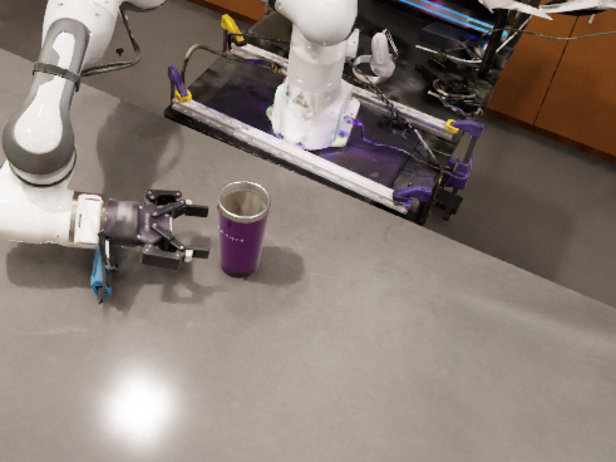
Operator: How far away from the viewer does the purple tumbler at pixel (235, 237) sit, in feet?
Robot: 4.2 feet.
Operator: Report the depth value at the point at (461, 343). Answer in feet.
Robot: 4.3 feet.
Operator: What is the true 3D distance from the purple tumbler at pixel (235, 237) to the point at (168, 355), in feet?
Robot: 0.7 feet.
